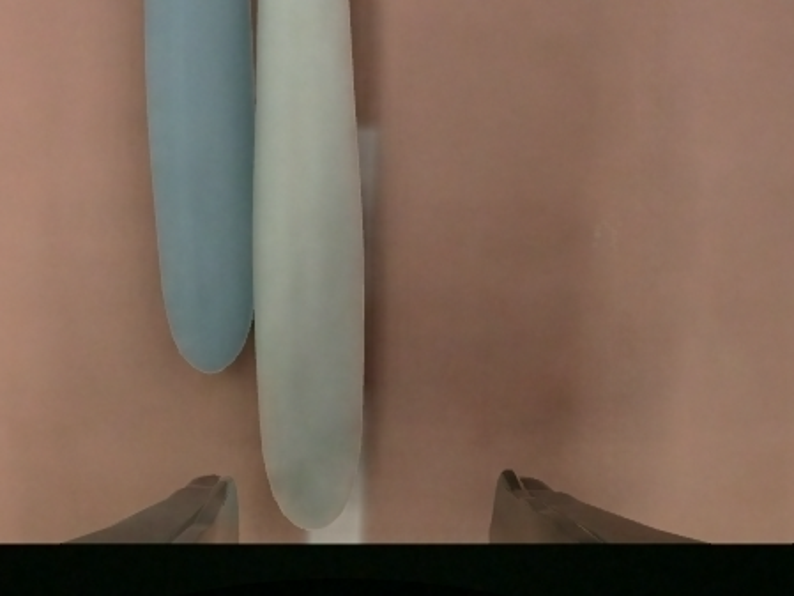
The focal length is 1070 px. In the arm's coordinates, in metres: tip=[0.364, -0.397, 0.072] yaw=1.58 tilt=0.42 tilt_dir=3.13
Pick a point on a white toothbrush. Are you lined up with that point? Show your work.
White toothbrush: at (308, 480)
Where the gripper would land: (361, 383)
Gap right in the picture ≈ -0.007 m
Gap up in the picture ≈ -0.010 m
Picture right, in the arm's axes = (cos(yaw), sin(yaw)) = (cos(1.58), sin(1.58)) = (-0.009, 1.000)
Picture up, in the arm's axes = (-sin(yaw), cos(yaw)) = (-1.000, -0.009)
Move = gap right * picture right + gap up * picture up = -0.007 * (-0.009, 1.000) + (-0.010) * (-1.000, -0.009) = (0.010, -0.007) m
Goal = tip + move = (0.364, -0.397) + (0.010, -0.007) = (0.374, -0.404) m
Distance to move = sqrt(0.010^2 + (-0.007)^2) = 0.012 m
Lined up (within 0.02 m)? 0.012 < 0.02, so yes
